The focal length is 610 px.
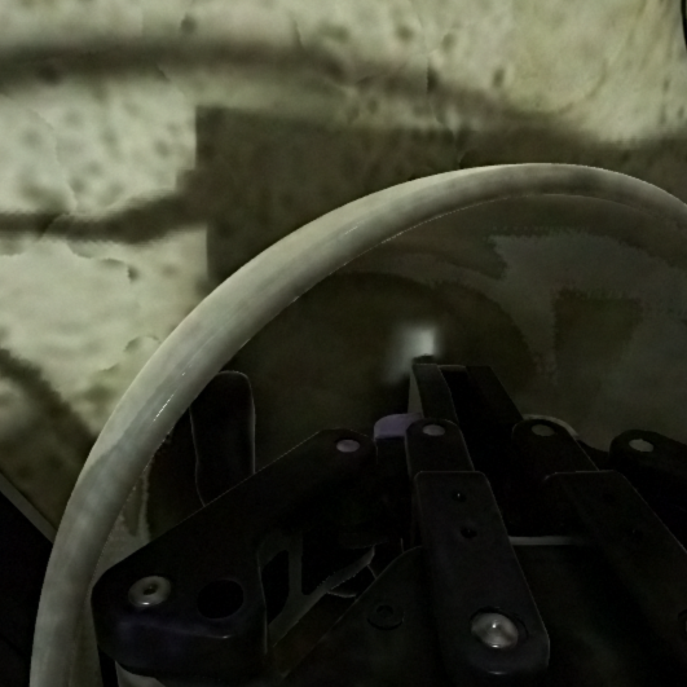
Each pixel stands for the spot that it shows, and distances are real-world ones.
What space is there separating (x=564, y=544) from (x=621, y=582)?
0.02 meters

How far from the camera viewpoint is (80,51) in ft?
0.42

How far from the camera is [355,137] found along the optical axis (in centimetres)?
16.0

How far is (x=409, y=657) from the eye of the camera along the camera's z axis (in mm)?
77

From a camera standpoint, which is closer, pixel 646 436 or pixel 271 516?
pixel 271 516

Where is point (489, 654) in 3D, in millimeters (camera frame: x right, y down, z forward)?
(16, 35, 69)

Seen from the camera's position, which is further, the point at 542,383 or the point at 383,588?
the point at 542,383

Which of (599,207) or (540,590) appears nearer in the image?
(540,590)

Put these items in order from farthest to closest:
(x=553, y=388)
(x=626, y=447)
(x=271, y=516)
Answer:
(x=553, y=388)
(x=626, y=447)
(x=271, y=516)

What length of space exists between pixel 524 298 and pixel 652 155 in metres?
0.09

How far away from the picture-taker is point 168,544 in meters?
0.09

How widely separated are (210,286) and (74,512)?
8.5 cm

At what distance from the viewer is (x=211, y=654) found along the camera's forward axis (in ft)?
0.26

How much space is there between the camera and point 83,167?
0.14 meters

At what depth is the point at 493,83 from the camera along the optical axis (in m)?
0.17

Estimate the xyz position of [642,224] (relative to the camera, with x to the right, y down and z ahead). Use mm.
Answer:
(55, -22, 111)

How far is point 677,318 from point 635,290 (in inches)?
0.46

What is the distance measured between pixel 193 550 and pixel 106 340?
0.07m

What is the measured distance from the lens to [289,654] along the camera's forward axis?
0.553 feet

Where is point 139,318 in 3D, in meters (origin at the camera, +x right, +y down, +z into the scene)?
(-0.049, -0.006, 0.150)

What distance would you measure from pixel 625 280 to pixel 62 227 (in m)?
0.13

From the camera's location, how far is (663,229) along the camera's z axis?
0.358 ft

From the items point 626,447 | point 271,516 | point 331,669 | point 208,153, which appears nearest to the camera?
point 331,669
